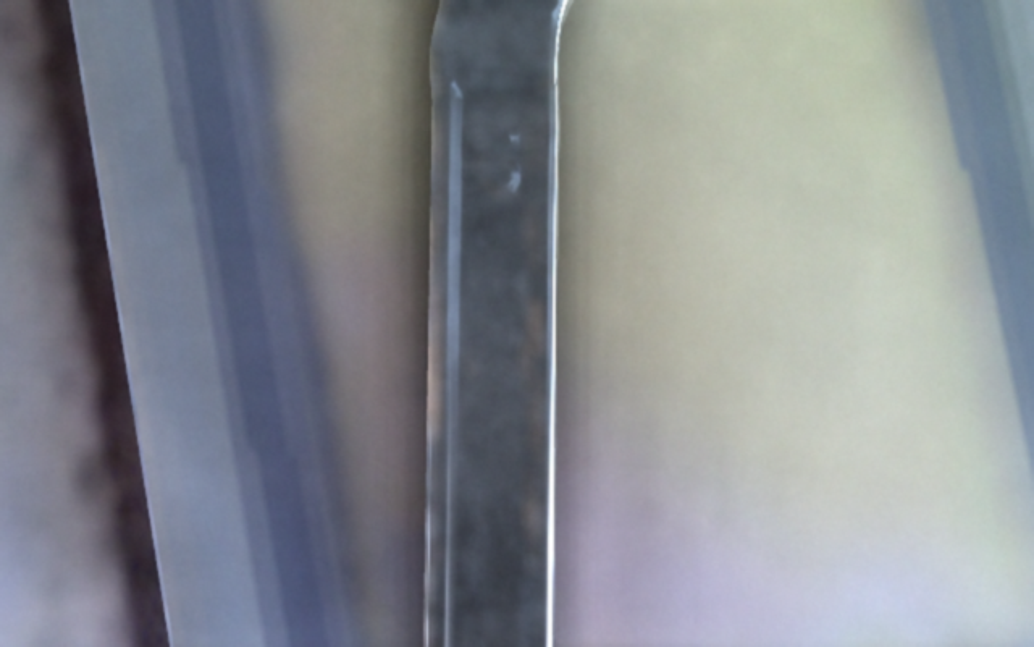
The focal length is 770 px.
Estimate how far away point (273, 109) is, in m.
0.10
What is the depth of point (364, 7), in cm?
10.3
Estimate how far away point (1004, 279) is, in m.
0.10
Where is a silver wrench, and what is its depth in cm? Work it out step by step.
Location: (488, 401)
Opposite edges: (428, 321), (557, 325)
Size in pixels = sqrt((557 - 428)^2 + (325 - 321)^2) = 129 px
Actual size ≈ 1.6 cm
Distance from the camera = focal length * actual size / size in pixels = 770 * 1.6 / 129 = 9.6 cm
